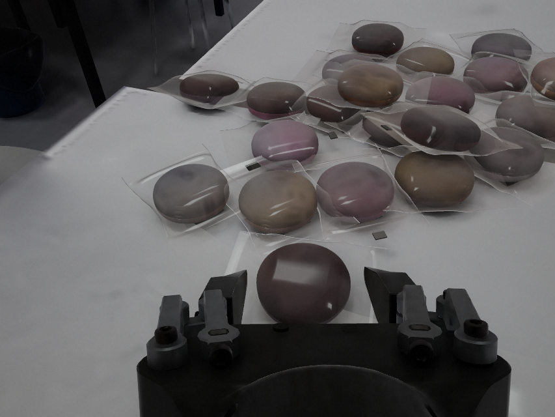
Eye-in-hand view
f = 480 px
the spot at (x=167, y=337) distance from lens:
11.7 cm
front-most of the dark bin at (x=12, y=73), the grey wrapped disc at (x=197, y=206):
the grey wrapped disc
camera range to the spot at (x=442, y=269):
24.9 cm
